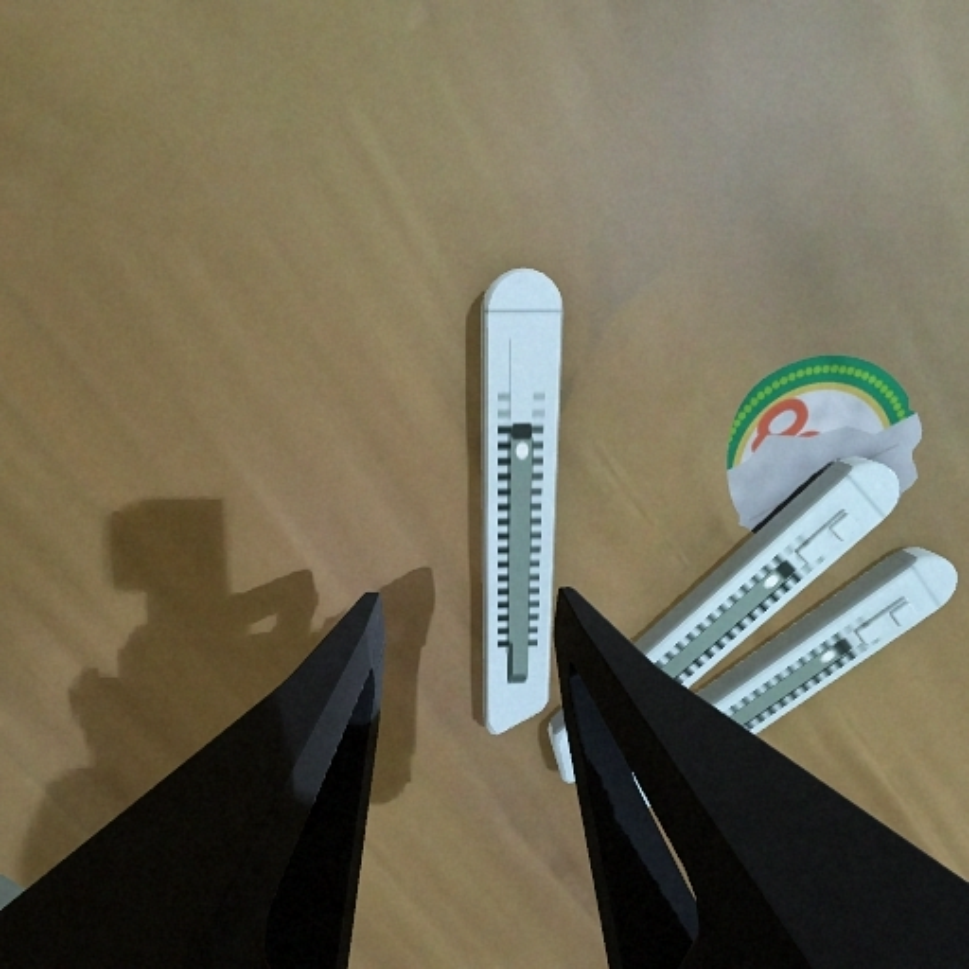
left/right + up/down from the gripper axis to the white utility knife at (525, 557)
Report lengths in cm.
Right by 1.8cm, down by 2.5cm

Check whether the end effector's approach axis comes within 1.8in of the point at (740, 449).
No

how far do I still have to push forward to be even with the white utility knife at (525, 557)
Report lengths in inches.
1.9in

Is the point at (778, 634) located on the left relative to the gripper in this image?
No

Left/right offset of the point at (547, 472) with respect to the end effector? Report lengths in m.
Right by 0.025m

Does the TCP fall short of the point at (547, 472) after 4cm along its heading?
Yes

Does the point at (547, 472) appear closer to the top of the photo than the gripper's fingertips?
Yes

